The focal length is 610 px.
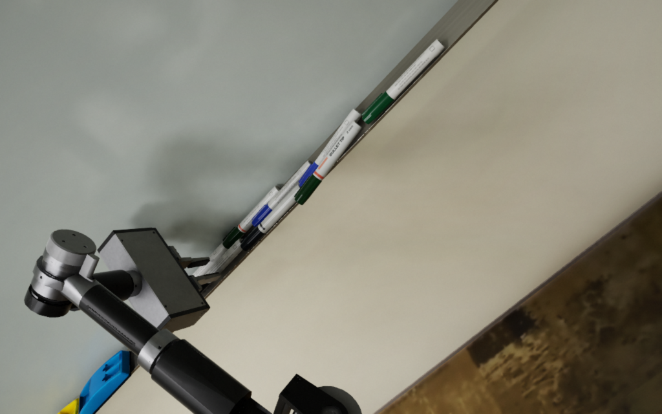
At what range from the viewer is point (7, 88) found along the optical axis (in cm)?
70.9

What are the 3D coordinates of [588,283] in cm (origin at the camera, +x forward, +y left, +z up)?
(140.0, -59.1, -17.4)

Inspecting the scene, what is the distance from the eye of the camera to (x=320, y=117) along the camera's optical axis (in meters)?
0.885

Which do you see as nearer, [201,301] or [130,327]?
[130,327]

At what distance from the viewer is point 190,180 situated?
0.890 m

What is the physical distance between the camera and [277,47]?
2.567 feet

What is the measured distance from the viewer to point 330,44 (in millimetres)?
804

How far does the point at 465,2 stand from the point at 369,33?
0.439 ft

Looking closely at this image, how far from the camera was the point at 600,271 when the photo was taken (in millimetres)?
1390

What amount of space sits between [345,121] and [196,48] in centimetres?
23.5

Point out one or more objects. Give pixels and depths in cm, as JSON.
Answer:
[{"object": "eraser", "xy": [104, 385], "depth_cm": 106.9}, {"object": "marker", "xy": [223, 265], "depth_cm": 97.6}]

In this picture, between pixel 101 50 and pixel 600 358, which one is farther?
pixel 600 358

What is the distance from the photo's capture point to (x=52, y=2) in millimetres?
659

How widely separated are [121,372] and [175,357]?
488mm

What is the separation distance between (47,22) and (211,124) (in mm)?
237

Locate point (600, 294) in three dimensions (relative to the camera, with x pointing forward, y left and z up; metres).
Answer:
(1.373, -0.608, -0.196)

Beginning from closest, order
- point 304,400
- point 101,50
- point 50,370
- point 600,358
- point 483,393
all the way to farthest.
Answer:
point 304,400 < point 101,50 < point 50,370 < point 600,358 < point 483,393

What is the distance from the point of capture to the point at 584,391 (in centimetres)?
132.8
